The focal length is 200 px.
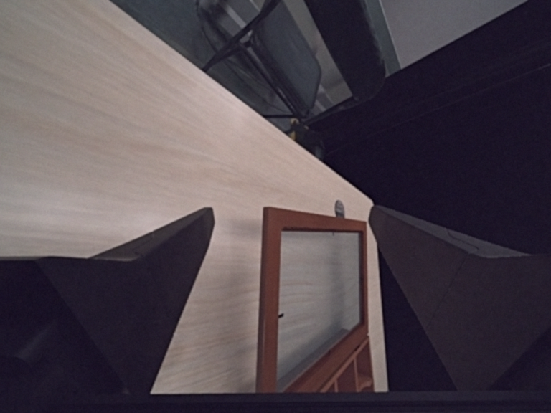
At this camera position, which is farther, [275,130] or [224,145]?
[275,130]

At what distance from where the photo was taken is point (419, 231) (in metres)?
0.075

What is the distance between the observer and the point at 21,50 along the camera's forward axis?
0.125 m

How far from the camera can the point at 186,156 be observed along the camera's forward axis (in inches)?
7.73

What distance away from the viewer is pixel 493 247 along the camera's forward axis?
6.1 cm

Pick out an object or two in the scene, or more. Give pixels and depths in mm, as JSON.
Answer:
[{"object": "folding chair", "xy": [360, 69], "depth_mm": 679}, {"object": "brown wooden compartment box", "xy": [330, 350], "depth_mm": 253}]

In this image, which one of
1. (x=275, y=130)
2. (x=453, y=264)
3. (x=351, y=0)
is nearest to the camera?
(x=453, y=264)

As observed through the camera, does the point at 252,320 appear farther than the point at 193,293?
Yes

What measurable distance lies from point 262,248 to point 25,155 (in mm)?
165

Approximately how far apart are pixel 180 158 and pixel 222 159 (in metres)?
0.048

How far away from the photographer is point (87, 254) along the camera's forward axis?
0.135m

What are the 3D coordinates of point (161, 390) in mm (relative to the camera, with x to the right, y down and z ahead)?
(-88, 142, 155)

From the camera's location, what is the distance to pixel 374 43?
1.976 ft

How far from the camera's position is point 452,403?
0.121ft

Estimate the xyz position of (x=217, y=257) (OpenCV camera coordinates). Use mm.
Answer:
(-60, 52, 206)

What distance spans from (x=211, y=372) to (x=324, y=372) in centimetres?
13.2

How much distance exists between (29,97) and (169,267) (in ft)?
0.512

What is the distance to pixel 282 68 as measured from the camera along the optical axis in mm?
763
